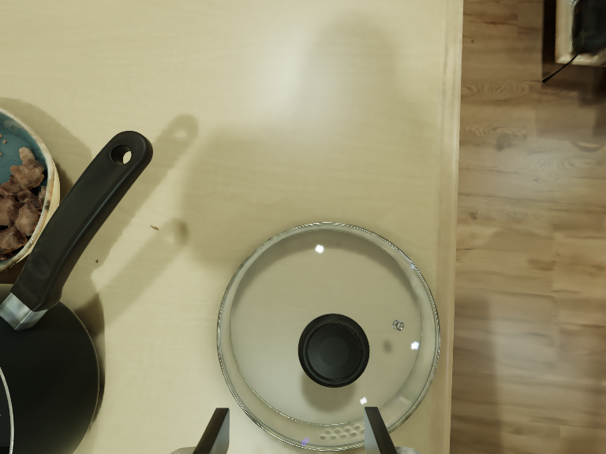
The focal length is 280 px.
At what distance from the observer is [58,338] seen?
0.831 ft

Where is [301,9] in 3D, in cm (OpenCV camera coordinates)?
(-0.2, -24.8, 32.1)

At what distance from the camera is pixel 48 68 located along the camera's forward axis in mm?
318

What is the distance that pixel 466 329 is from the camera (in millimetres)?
1037

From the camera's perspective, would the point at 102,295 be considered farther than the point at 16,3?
No

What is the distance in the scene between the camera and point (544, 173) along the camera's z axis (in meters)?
1.082

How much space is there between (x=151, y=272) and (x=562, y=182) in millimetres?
1409

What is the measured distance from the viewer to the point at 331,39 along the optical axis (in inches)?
12.49

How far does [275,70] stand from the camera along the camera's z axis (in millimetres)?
315

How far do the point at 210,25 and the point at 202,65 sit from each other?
4.8 cm

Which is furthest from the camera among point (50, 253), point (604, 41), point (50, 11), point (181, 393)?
point (604, 41)

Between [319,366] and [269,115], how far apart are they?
0.832ft

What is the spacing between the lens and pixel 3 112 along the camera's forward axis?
27.8 centimetres

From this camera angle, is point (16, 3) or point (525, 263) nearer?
point (16, 3)

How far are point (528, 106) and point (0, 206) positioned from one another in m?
1.511

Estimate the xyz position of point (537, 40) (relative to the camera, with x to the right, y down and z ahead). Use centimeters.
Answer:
(93.9, -74.7, 112.6)

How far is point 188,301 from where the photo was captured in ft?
0.967

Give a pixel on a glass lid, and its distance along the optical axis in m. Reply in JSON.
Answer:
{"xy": [348, 285], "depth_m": 0.247}
